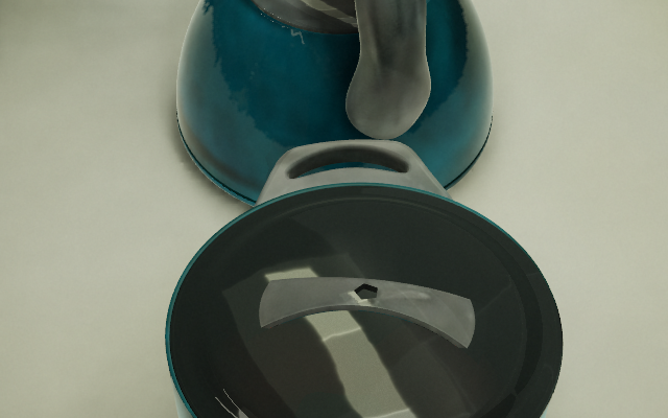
Query: Using depth, how far is the point at (287, 125) from the teal pot near (306, 159)? Roughly is fine.
Result: about 7 cm
Query: how far is the point at (360, 87) from the point at (480, 189) in real life
Roughly is fine.
Result: about 8 cm
Query: Distance between the point at (351, 73) and the point at (323, 277) please
Roughly is fine.
Result: about 13 cm
